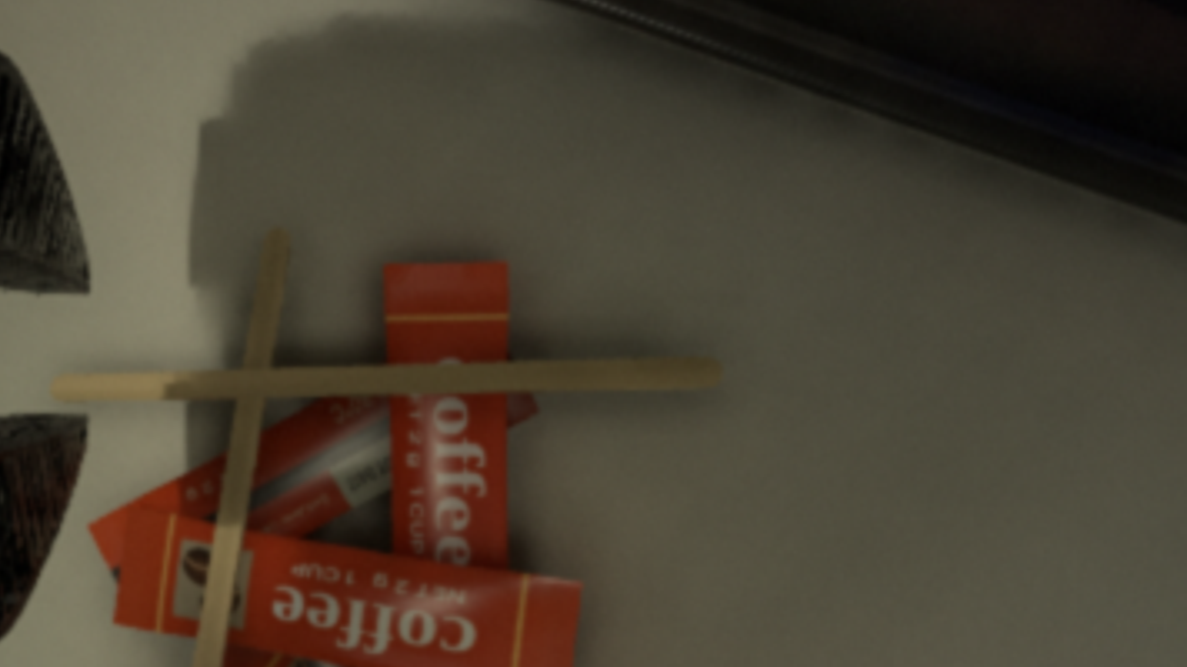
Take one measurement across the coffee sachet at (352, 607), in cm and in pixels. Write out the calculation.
True span ~ 6.9 cm
Endpoints: (233, 588), (573, 644)
Span in pixels = sqrt((573 - 233)**2 + (644 - 588)**2) = 345 px
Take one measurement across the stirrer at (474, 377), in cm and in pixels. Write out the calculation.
True span ~ 13.9 cm
Endpoints: (50, 386), (723, 372)
Span in pixels = sqrt((723 - 50)**2 + (386 - 372)**2) = 673 px
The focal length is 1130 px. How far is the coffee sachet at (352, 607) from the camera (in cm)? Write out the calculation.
Depth = focal length * true span / span in pixels = 1130 * 6.9 / 345 = 22.6 cm
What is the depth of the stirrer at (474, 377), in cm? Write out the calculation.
Depth = focal length * true span / span in pixels = 1130 * 13.9 / 673 = 23.3 cm
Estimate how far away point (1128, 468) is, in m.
0.216
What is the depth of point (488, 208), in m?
0.233
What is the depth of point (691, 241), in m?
0.227
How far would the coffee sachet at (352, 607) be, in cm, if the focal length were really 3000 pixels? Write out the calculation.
Depth = focal length * true span / span in pixels = 3000 * 6.9 / 345 = 60.0 cm
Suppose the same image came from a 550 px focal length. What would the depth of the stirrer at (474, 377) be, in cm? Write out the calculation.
Depth = focal length * true span / span in pixels = 550 * 13.9 / 673 = 11.4 cm
